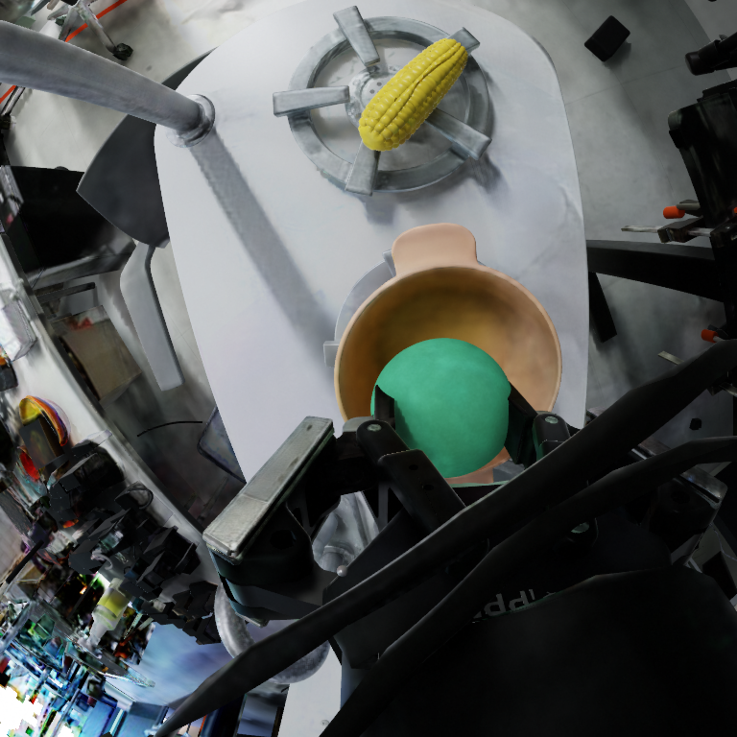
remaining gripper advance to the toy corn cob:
46 millimeters
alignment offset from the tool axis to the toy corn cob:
left by 11 millimeters; up by 150 millimeters
